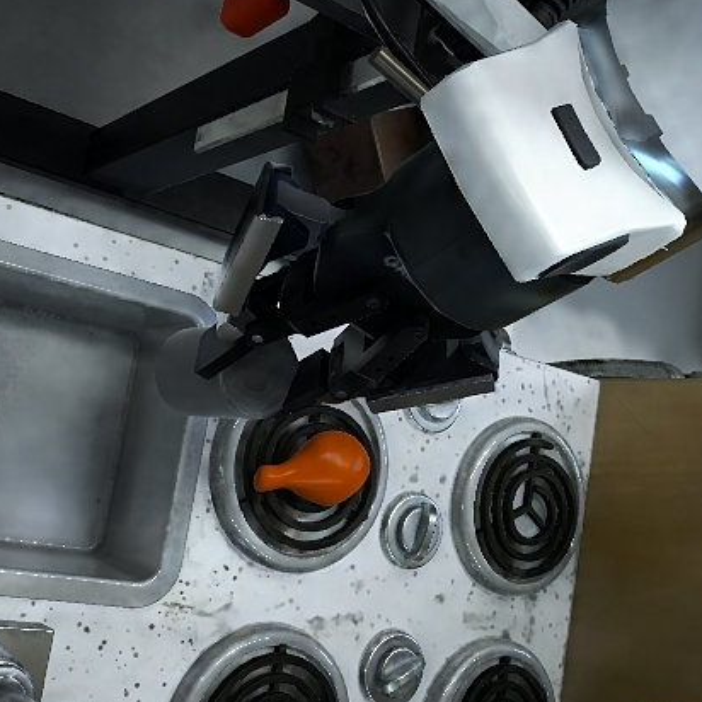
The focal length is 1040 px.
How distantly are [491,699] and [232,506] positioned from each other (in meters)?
0.272

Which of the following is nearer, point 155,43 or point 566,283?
point 566,283

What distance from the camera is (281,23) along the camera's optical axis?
1.350 m

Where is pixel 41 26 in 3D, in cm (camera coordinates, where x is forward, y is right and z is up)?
(115.2, -34.4, 36.1)

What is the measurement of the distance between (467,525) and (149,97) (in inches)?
28.39

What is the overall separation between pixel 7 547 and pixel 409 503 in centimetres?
26.8

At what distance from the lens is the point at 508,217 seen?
29.3 cm

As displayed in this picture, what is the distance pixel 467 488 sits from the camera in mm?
747

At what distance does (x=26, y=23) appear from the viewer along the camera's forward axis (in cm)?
114.2

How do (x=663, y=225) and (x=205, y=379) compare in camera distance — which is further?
(x=205, y=379)

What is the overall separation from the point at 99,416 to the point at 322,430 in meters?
0.142

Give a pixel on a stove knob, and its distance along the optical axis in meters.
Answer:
(416, 525), 0.716 meters

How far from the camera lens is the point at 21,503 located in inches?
24.68

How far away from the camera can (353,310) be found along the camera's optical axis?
1.322ft

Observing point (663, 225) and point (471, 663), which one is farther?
point (471, 663)

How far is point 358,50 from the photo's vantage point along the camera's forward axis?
587 millimetres

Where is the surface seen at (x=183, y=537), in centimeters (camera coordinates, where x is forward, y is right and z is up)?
(61.8, -10.0, -11.1)

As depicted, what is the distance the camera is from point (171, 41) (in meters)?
1.251
